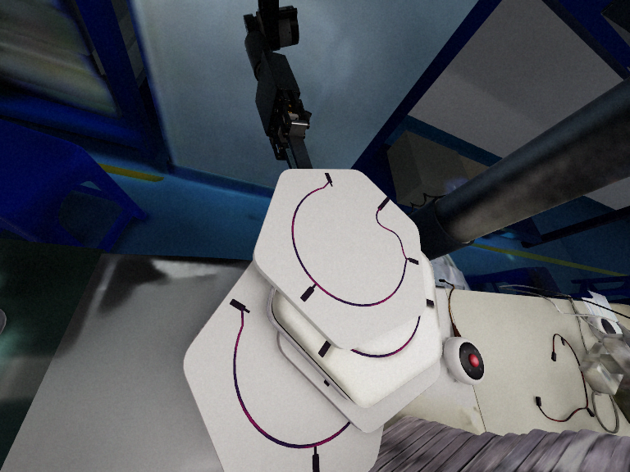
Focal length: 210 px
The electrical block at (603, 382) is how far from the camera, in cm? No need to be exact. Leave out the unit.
57

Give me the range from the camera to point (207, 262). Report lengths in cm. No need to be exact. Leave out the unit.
35

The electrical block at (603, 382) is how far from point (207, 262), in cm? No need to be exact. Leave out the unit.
103

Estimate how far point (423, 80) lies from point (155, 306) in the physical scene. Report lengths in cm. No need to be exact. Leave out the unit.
113

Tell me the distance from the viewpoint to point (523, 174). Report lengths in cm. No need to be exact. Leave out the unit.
40

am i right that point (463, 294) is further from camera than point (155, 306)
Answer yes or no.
yes

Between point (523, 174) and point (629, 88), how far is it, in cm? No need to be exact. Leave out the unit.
15

